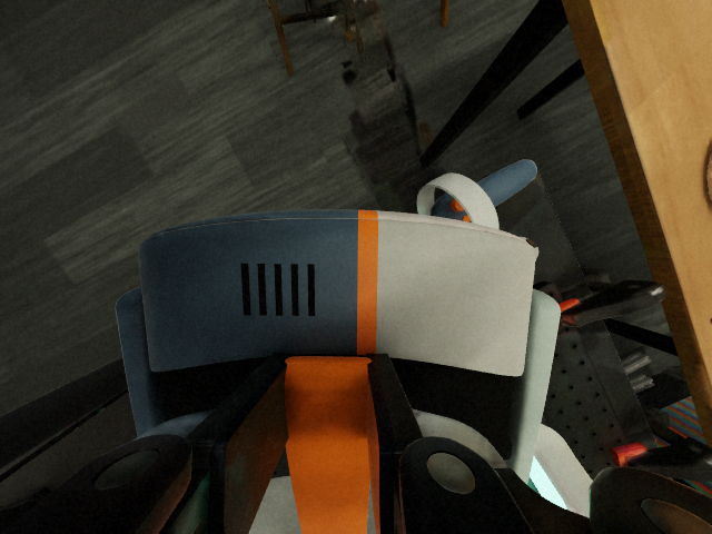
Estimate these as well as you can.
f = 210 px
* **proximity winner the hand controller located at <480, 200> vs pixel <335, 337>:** pixel <335, 337>
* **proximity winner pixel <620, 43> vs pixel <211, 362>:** pixel <211, 362>
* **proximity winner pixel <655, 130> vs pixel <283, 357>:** pixel <283, 357>
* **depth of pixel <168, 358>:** 7.4 cm
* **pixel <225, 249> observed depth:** 6.5 cm
